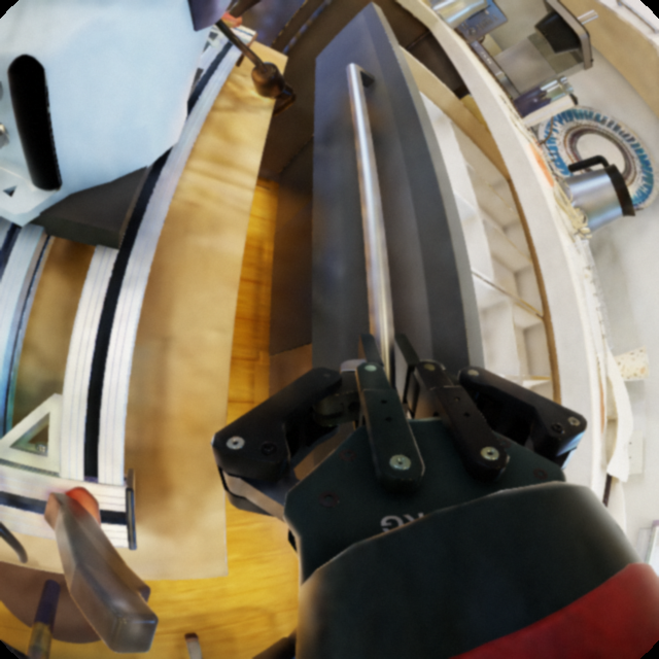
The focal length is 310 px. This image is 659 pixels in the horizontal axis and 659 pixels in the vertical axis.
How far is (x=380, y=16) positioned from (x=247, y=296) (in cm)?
90.3

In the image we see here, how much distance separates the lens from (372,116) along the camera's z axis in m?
0.246

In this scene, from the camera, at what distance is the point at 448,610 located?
0.082ft

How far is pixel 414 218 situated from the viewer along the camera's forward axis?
19.3 centimetres

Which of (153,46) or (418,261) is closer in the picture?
(153,46)

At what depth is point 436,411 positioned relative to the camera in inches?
3.94

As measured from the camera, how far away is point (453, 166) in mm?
456

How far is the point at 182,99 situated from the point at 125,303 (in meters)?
0.123

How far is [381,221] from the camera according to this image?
0.592 ft

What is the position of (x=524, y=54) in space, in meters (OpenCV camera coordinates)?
(0.615, -0.869, 0.568)

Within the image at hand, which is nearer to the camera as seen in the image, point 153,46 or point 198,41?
point 153,46

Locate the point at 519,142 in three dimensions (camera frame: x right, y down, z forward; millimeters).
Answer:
(267, -263, 327)

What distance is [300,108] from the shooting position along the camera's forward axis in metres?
0.776

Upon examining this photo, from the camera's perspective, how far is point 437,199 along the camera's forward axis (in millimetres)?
179

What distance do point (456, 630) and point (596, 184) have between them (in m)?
0.825

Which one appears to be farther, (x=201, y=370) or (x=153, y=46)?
(x=201, y=370)

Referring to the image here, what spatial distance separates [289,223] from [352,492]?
0.922 metres

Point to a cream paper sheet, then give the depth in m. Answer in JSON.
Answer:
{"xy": [622, 429], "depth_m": 0.386}
